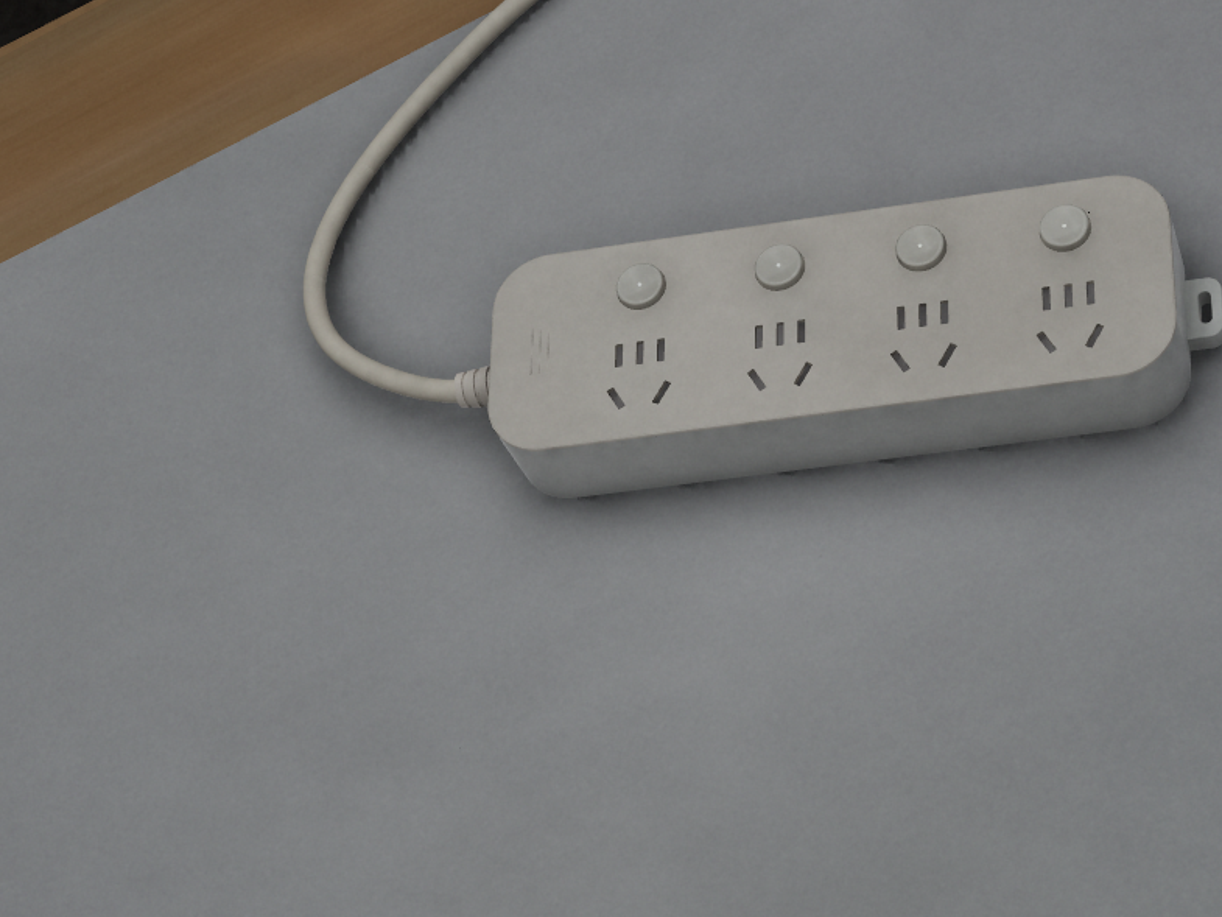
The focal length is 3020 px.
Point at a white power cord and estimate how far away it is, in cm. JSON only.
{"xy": [349, 200], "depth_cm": 96.5}
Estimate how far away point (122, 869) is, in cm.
88.0
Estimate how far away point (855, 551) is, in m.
0.873
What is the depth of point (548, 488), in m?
0.898
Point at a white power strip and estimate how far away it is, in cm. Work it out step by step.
Location: (902, 346)
Edges: (456, 393), (1221, 288)
Size in pixels = √((1221 − 456)² + (393 − 288)²) = 772 px
Real size ≈ 22.8 cm
Distance = focal length × real size ÷ size in pixels = 3020 × 22.8 ÷ 772 = 89.2 cm
